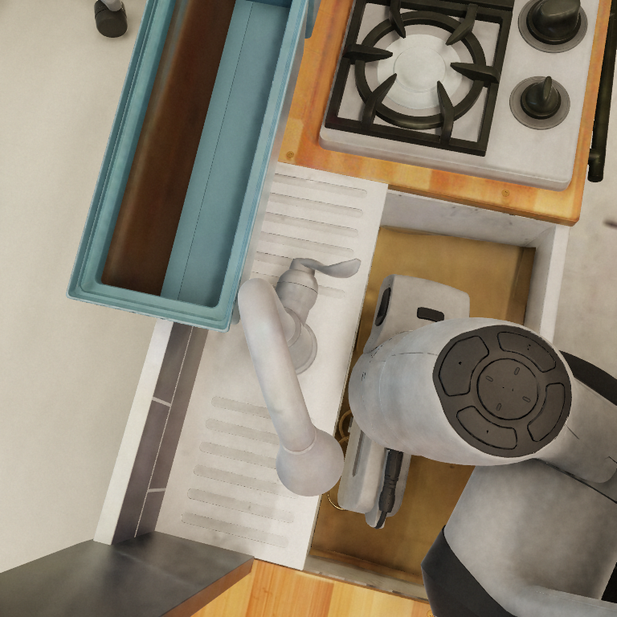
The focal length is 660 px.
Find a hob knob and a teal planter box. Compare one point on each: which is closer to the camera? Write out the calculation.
Hob knob: at (561, 25), depth ≈ 57.2 cm
Teal planter box: at (199, 227), depth ≈ 46.5 cm
Depths: 46.5 < 57.2
Answer: teal planter box
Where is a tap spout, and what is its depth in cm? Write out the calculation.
Position in the image: (316, 451)
Edge pixels: (267, 281), (317, 495)
Size in the image = √((317 - 267)² + (495 - 281)²) = 220 px
True size ≈ 12.9 cm
Distance from the camera = focal length · true size / size in the image = 660 · 12.9 / 220 = 38.7 cm
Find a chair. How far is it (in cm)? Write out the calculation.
Position in the image: (116, 26)
Edge pixels: (94, 18), (126, 18)
Size in the image = 126 - 94 = 32 px
True size ≈ 6.0 cm
Distance from the camera = focal length · true size / size in the image = 660 · 6.0 / 32 = 123.8 cm
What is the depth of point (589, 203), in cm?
117.1
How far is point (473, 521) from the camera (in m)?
0.390
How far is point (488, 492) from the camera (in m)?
0.394
